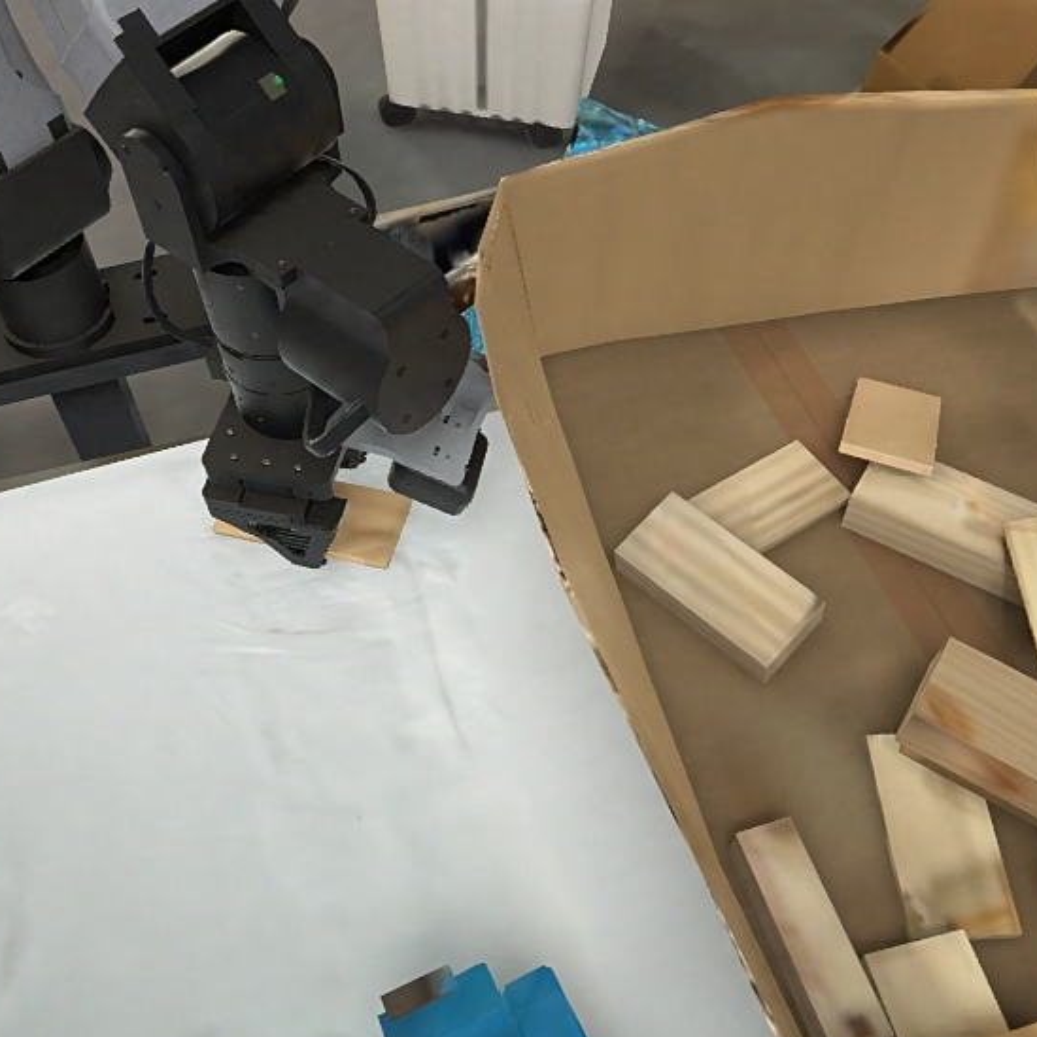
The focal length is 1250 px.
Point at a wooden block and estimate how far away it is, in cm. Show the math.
Position in the image: (830, 958)
Opposite edges: (774, 956), (842, 926)
Size in the image = sqrt((842 - 774)^2 + (956 - 926)^2) = 74 px
Physical size ≈ 3.2 cm
Distance from the camera = focal length * physical size / size in the image = 1250 * 3.2 / 74 = 54.1 cm
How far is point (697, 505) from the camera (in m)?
0.668
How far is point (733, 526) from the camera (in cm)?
66.0
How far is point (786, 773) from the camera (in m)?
0.586
